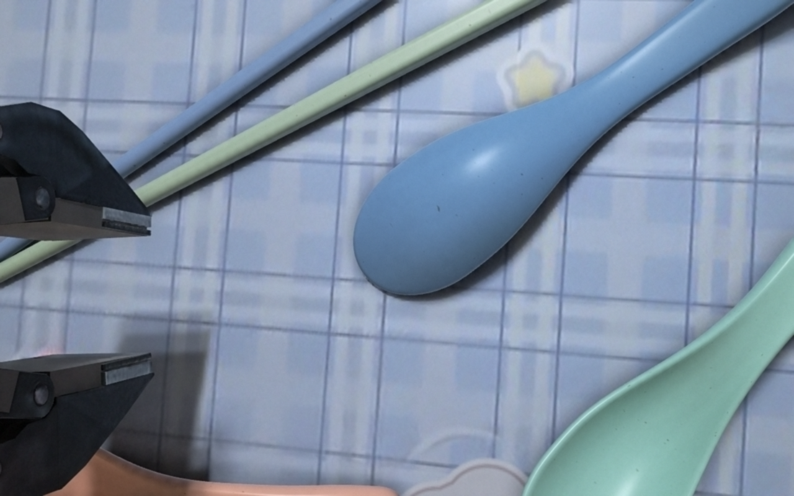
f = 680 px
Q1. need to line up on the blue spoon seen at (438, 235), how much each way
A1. right: 8.2 cm, then up: 1.6 cm

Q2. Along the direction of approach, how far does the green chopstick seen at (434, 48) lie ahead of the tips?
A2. approx. 4.0 cm

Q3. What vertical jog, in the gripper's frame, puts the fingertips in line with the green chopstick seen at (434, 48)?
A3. up: 7.2 cm

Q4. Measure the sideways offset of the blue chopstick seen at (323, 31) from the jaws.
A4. right: 4.6 cm

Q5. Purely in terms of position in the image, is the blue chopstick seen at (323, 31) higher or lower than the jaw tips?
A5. higher

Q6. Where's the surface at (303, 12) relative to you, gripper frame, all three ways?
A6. right: 3.8 cm, then up: 8.8 cm, then forward: 4.7 cm

